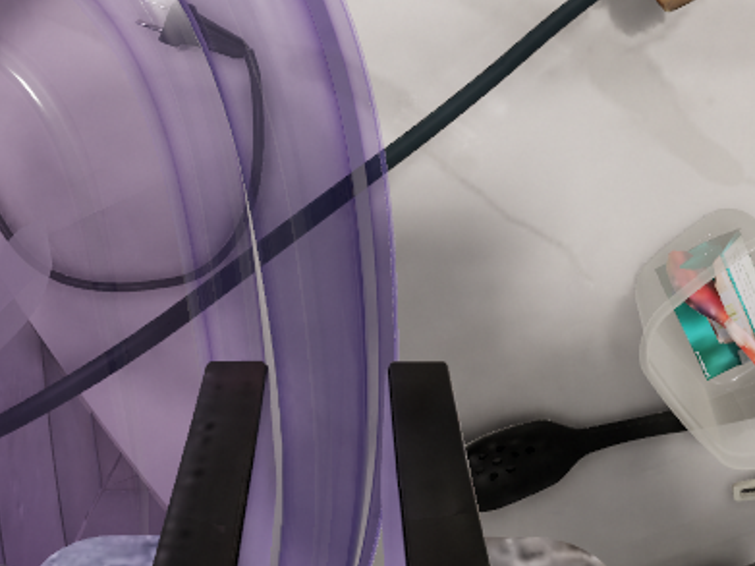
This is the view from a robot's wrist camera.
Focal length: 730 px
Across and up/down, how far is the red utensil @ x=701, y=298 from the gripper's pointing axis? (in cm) 20.9 cm to the right, 13.5 cm down
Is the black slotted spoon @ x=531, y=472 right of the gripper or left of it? right
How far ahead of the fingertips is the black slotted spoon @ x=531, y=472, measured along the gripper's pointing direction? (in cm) 29.0 cm
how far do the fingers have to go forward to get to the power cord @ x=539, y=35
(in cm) 22.0 cm
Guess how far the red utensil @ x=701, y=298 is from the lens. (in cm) 38.1 cm
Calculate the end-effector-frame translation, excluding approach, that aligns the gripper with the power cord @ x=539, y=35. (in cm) 8.3 cm to the right, 1.4 cm up
